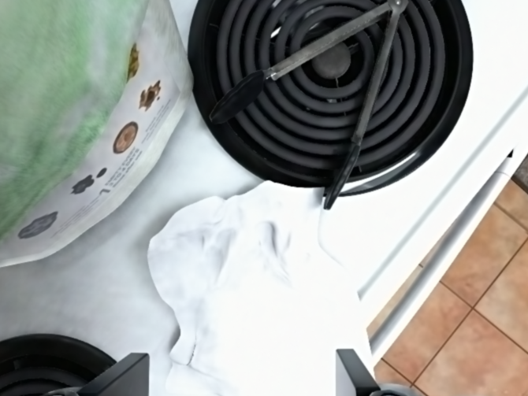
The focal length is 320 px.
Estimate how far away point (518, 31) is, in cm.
28.2
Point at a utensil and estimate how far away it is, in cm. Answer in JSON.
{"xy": [243, 91], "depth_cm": 24.1}
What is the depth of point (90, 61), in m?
0.126
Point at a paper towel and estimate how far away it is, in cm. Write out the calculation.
Position in the image: (262, 256)
Endpoints: (172, 308), (352, 283)
Size in the image = √((352 − 172)² + (308 − 283)²) = 182 px
Actual size ≈ 14.2 cm
Depth = focal length × actual size / size in the image = 320 × 14.2 / 182 = 25.0 cm
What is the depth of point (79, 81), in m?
0.126
